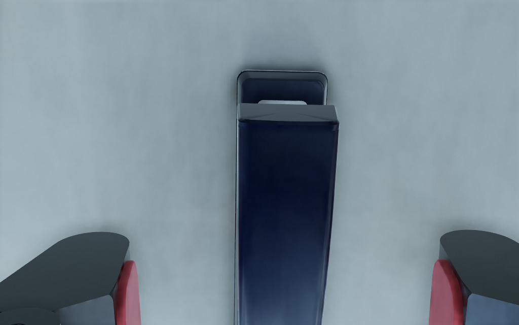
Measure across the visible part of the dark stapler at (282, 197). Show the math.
Physical size ≈ 2.7 cm
Edge pixels: (235, 197), (334, 198)
Size in pixels = √((334 − 235)² + (198 − 197)²) = 99 px
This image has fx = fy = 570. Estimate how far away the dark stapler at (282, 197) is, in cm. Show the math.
Depth = focal length × physical size / size in pixels = 570 × 2.7 / 99 = 15.5 cm
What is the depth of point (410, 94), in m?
0.202
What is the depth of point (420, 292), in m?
0.223
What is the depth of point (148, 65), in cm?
19.9
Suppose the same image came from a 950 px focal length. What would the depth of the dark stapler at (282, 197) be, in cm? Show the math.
Depth = focal length × physical size / size in pixels = 950 × 2.7 / 99 = 25.9 cm
